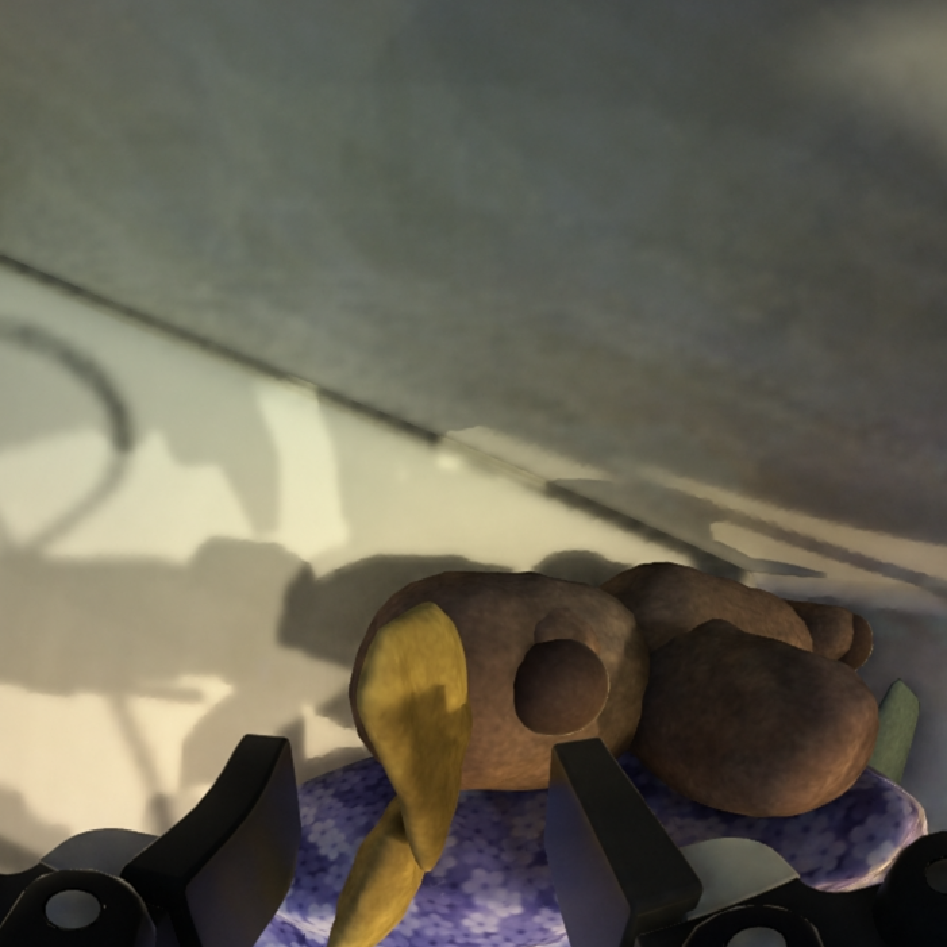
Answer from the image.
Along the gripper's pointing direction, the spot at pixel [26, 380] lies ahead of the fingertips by 3.7 centimetres.
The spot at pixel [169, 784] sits 10.6 centimetres from the gripper's fingertips.
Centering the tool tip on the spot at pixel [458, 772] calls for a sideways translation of 0.6 centimetres right.
